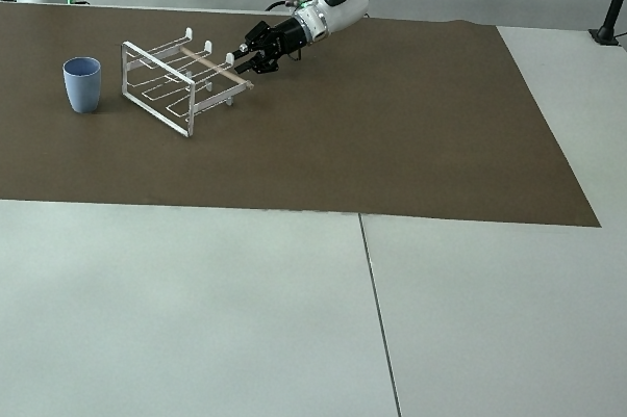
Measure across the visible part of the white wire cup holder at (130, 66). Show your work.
Real size ≈ 24.9 cm
Edge pixels: (126, 41), (220, 103)
Size in pixels = sqrt((220 - 126)^2 + (103 - 41)^2) = 113 px
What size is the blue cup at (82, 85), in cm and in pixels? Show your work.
Real size ≈ 12.1 cm
Edge pixels: (82, 57), (82, 113)
Size in pixels = 113 - 57 = 56 px
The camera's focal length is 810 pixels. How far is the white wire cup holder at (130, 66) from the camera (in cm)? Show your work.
Depth = focal length * real size / size in pixels = 810 * 24.9 / 113 = 178.5 cm
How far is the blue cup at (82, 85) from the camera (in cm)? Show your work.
Depth = focal length * real size / size in pixels = 810 * 12.1 / 56 = 175.0 cm
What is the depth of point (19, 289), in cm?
134.9
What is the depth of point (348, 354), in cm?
127.6
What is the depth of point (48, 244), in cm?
143.7
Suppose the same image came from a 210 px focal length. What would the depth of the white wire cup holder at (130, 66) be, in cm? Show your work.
Depth = focal length * real size / size in pixels = 210 * 24.9 / 113 = 46.3 cm
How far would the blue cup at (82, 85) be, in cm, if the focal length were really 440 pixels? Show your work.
Depth = focal length * real size / size in pixels = 440 * 12.1 / 56 = 95.1 cm
